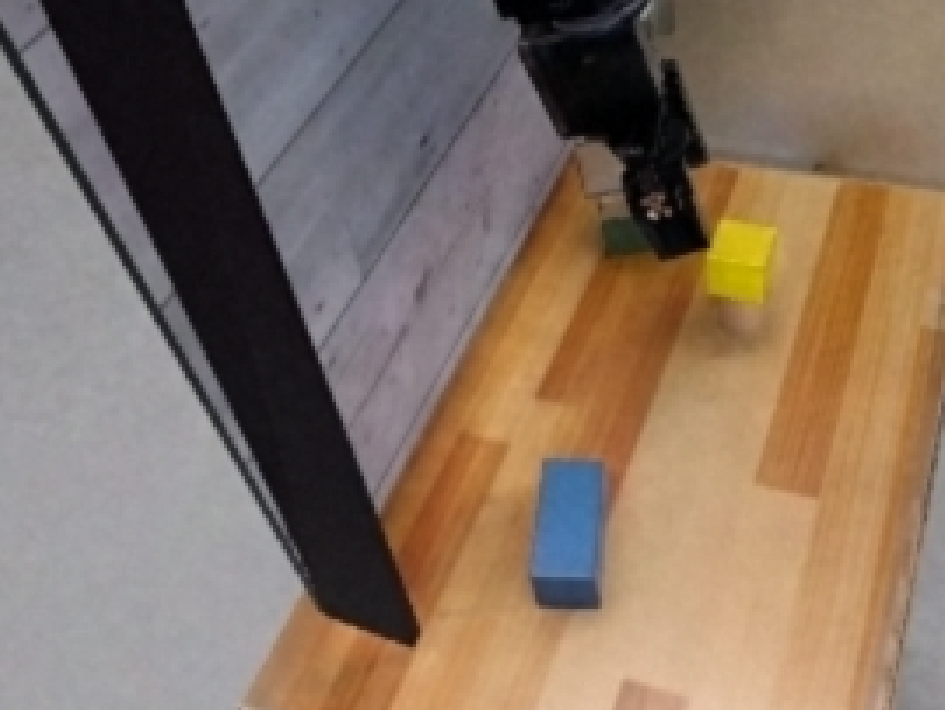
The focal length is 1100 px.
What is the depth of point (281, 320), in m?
0.345
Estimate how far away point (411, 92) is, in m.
0.483
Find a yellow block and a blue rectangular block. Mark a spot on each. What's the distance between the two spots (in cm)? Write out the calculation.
Yellow block: pixel (733, 260), depth ≈ 53.9 cm
Blue rectangular block: pixel (558, 557), depth ≈ 47.1 cm
Gap in the image plane ≈ 15.4 cm
Depth gap = 53.9 - 47.1 = 6.8 cm
Straight-line distance = √(gap in the image plane² + depth gap²) = √(15.4² + 6.8²) = 16.8 cm
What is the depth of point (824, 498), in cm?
50.8
